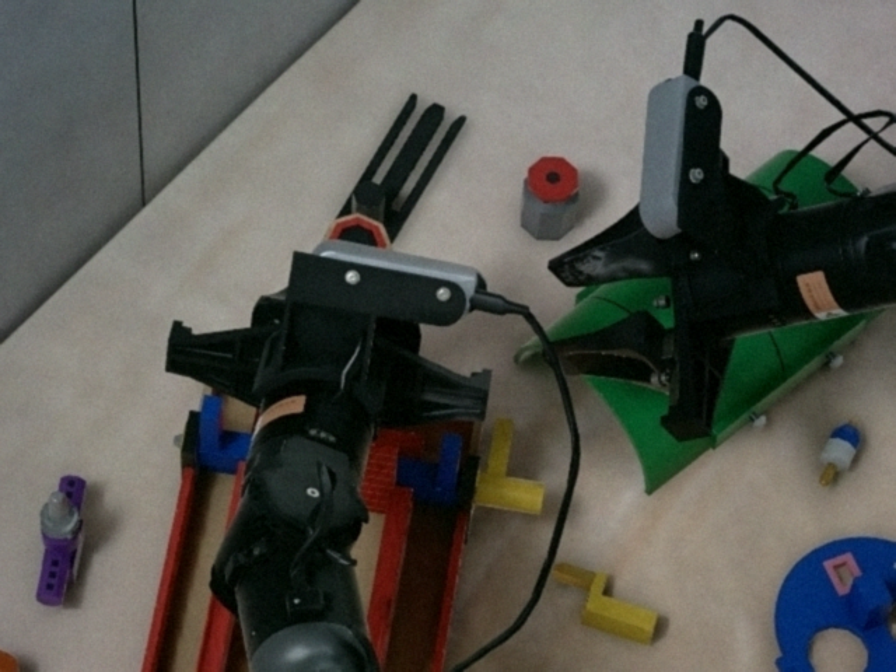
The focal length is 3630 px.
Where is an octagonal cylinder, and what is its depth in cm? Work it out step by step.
Pixel: (550, 200)
Opposite edges: (520, 198), (578, 198)
Size in pixels = 578 - 520 = 58 px
Real size: about 3.2 cm
Depth = focal length * real size / size in pixels = 3630 * 3.2 / 58 = 200.3 cm
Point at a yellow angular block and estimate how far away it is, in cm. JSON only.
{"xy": [601, 608], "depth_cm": 195.0}
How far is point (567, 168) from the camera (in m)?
2.05
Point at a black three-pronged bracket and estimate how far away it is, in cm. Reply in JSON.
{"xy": [377, 209], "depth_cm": 204.5}
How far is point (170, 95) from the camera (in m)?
2.03
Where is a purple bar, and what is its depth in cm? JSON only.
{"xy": [67, 541], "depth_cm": 193.0}
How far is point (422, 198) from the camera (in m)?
2.09
